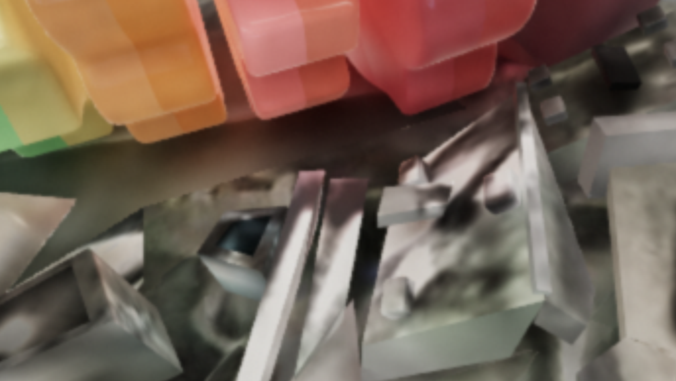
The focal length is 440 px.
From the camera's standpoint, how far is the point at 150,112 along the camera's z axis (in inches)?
4.58

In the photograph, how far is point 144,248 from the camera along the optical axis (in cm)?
12.4

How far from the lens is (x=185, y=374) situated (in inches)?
4.71

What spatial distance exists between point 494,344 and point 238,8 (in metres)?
0.088

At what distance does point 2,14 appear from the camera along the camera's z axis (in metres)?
0.093

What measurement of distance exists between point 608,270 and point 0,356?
0.439 feet

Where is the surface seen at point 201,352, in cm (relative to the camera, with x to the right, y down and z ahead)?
(-3.9, 4.6, 12.3)

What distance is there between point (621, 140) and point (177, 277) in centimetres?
10.7

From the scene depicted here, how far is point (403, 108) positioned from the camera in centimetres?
13.9

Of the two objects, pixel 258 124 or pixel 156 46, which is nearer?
pixel 156 46

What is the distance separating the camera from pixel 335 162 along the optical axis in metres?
0.133

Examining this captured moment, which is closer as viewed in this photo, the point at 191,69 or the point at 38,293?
the point at 38,293

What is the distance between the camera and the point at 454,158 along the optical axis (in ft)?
0.286

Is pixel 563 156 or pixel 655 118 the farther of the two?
pixel 563 156

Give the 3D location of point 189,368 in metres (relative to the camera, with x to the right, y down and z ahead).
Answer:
(-0.041, 0.049, 0.121)

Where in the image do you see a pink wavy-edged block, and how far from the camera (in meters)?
[297, 54], 0.109 meters

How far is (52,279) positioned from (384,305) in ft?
0.222

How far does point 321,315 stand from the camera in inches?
3.60
